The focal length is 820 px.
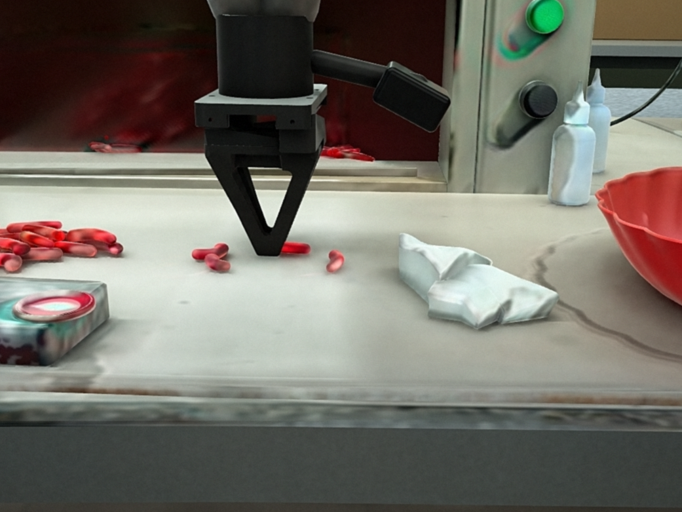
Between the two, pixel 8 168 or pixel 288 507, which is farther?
pixel 288 507

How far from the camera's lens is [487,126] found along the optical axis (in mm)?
668

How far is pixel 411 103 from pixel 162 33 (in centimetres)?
35.4

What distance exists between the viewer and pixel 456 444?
1.068 feet

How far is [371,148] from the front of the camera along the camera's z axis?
76.5cm

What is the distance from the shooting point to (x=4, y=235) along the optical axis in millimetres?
534

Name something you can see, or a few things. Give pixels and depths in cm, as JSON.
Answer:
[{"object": "white crumpled tissue", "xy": [451, 292], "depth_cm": 41.7}, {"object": "flat rectangular block", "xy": [35, 304], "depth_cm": 38.2}, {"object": "curved red rod", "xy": [94, 235], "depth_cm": 51.6}]

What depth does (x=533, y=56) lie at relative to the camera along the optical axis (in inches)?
25.57

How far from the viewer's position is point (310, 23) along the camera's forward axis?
47.4cm

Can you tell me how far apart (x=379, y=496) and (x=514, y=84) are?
0.419 m

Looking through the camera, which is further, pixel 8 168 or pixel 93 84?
pixel 93 84

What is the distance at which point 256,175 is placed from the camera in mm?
705

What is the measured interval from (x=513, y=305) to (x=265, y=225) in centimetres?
18.0

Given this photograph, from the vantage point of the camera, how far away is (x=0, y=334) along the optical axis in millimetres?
361

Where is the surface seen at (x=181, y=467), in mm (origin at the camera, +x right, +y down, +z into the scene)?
(-65, 85, 330)

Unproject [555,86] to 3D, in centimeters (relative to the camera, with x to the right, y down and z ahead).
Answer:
(17.2, -13.6, 65.7)

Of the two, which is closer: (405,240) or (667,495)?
(667,495)

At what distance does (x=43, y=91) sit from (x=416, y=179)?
0.353 meters
